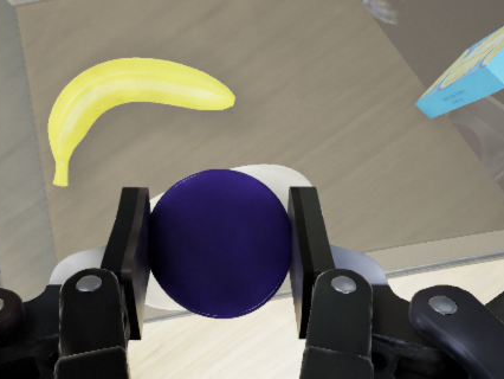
Relative to the hand, does the yellow banana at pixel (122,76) fall on the left or right?
Answer: Looks like left.
Tool tip moves 400 millimeters along its heading. Still short of the yellow banana afterwards? Reply YES or NO.
Answer: NO.
The blue box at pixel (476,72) — how far ahead of the fingertips along the approach axis?
Answer: Estimated 218 millimeters.
In which direction and by how much should the end effector translate sideways to align with the blue box?
Answer: From here, 168 millimeters to the right.
